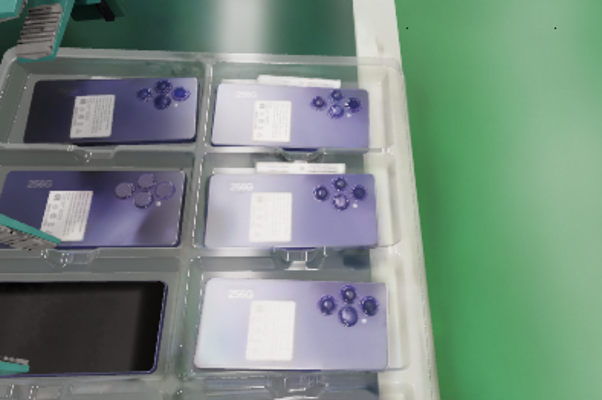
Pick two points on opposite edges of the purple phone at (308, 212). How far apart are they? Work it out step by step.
Physical size ≈ 16.4 cm
Edge pixels: (204, 212), (377, 212)
Size in the image = 377 − 204 = 173 px
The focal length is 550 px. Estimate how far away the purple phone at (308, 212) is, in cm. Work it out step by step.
Depth = focal length × physical size / size in the image = 550 × 16.4 / 173 = 52.1 cm
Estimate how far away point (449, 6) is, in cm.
72.3
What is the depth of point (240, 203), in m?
0.53
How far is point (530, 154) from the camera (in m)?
0.62
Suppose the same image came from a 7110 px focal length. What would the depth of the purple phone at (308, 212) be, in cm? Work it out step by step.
Depth = focal length × physical size / size in the image = 7110 × 16.4 / 173 = 674.0 cm
